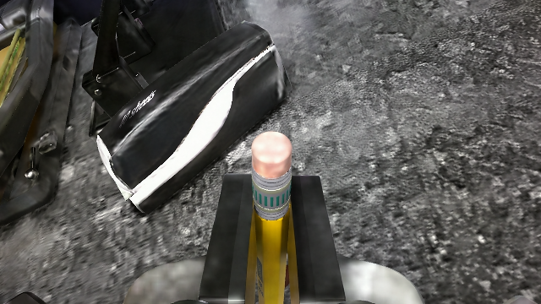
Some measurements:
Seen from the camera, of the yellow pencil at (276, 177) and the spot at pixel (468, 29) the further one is the spot at pixel (468, 29).
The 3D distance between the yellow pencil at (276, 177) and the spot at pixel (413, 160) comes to 219mm.
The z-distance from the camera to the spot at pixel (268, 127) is 345mm.
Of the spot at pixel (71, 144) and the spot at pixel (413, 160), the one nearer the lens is the spot at pixel (413, 160).
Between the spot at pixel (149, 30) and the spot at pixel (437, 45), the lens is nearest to the spot at pixel (437, 45).
